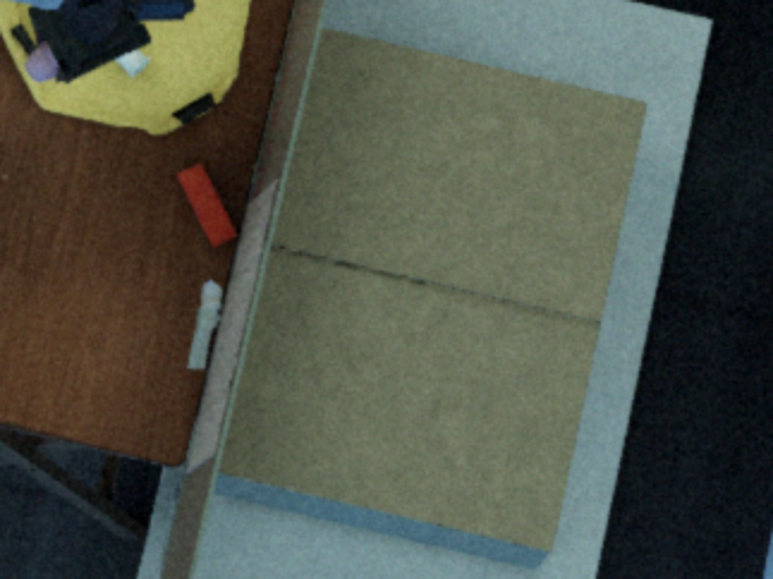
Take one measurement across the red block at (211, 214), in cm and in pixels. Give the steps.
Actual span ≈ 8.7 cm
Edges: (189, 169), (224, 241)
Apparent span = √((224 − 189)² + (241 − 169)²) = 80 px
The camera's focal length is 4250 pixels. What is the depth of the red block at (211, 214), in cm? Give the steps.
Depth = focal length × actual span ÷ apparent span = 4250 × 8.7 ÷ 80 = 462.2 cm
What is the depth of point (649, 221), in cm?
466.7
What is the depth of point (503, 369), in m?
4.49
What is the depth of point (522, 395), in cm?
448.1
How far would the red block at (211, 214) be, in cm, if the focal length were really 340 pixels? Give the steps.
Depth = focal length × actual span ÷ apparent span = 340 × 8.7 ÷ 80 = 37.0 cm
